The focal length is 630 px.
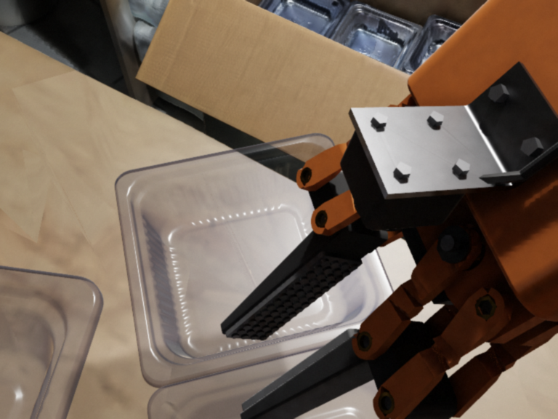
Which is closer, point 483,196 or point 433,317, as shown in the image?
point 483,196

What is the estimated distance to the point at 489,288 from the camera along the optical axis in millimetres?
162

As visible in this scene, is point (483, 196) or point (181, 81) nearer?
point (483, 196)

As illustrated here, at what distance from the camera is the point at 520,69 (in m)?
0.157

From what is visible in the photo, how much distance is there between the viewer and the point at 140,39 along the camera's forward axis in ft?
5.241

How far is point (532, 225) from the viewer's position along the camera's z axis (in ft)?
0.488

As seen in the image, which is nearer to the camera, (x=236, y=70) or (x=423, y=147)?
(x=423, y=147)

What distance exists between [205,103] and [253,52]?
0.071m

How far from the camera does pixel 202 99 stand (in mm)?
639

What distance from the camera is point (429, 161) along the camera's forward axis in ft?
0.494

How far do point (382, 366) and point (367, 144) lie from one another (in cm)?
7.4

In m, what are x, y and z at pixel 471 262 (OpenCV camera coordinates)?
(0.052, 0.014, 0.169)

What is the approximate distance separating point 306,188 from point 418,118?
0.236 ft

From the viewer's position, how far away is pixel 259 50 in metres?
0.622

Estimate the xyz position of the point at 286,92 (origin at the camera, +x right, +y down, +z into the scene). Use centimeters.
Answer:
(0.8, -11.6, 62.0)

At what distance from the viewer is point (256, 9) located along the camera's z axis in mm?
620

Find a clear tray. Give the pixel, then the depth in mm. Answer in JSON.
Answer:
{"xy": [373, 14], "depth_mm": 838}
